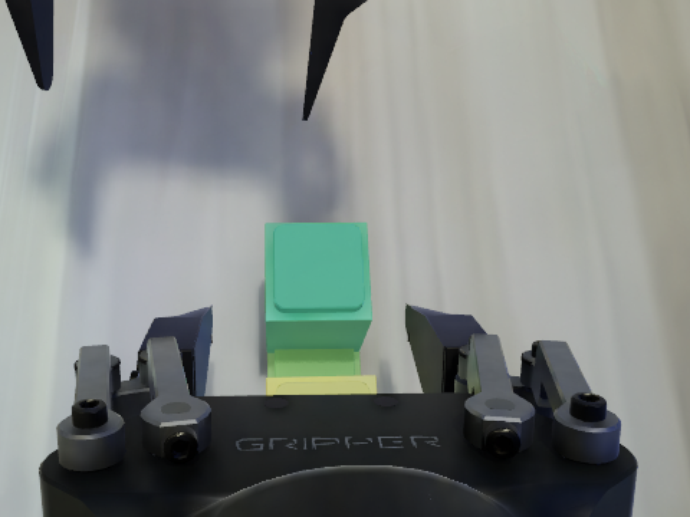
Q1. Find the distance between the surface at 121,493 and the camera.
A. 11 cm
B. 5 cm
A1. A

Q2. Which is farther from the spot the photo was taken from, the surface at 400,501 or the green square brick @ 309,266?
A. the surface at 400,501
B. the green square brick @ 309,266
A2. B

Q3. How far away from the viewer does the surface at 161,401 sit?
A. 7 cm
B. 13 cm
A3. B

Q4. Do you think the surface at 538,478 or the surface at 357,490 is closer to the camera?
A. the surface at 538,478
B. the surface at 357,490
A4. B

